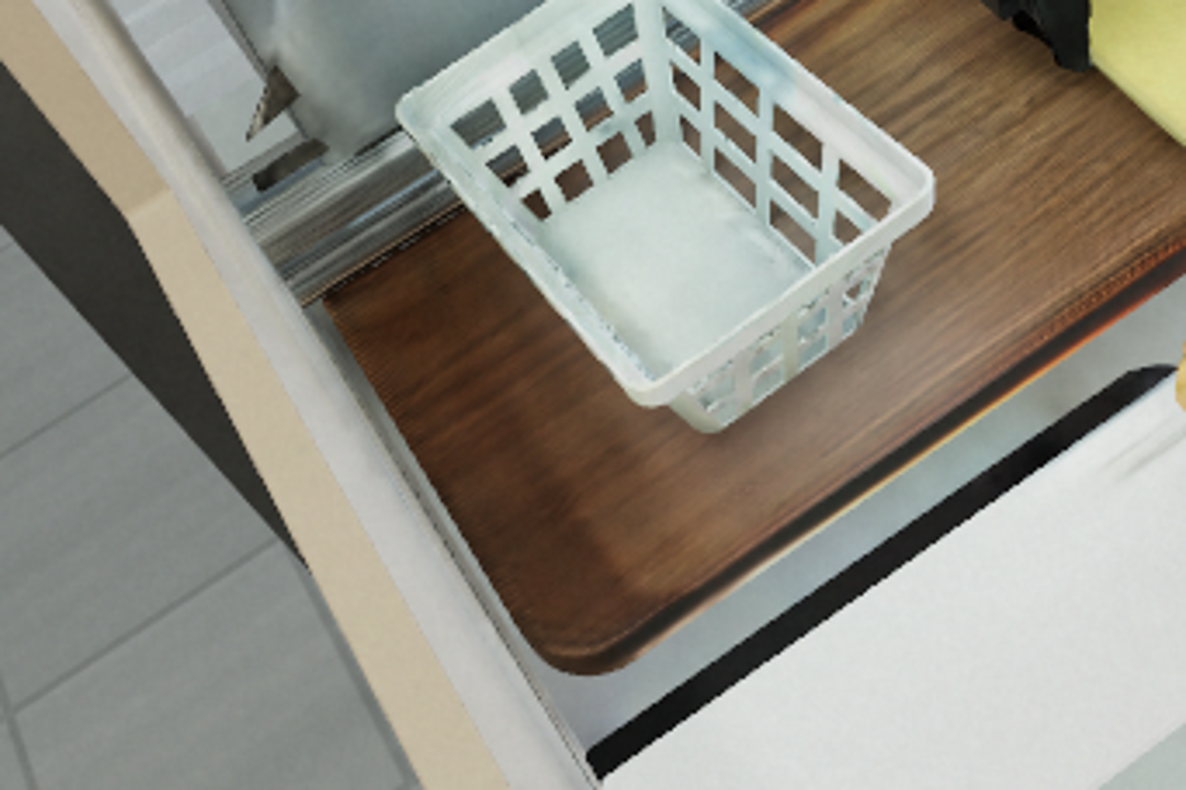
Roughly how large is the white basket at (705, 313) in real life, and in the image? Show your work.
True size ≈ 14.4 cm
Edge pixels: (541, 4), (833, 346)
Apparent size = √((833 − 541)² + (346 − 4)²) = 450 px
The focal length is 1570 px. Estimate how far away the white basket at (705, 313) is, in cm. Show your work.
Distance = focal length × true size / apparent size = 1570 × 14.4 / 450 = 50.2 cm
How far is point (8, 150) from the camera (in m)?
0.279
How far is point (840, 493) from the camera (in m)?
0.440
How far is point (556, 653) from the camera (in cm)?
43.0
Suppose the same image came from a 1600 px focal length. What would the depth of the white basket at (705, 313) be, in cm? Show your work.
Distance = focal length × true size / apparent size = 1600 × 14.4 / 450 = 51.2 cm
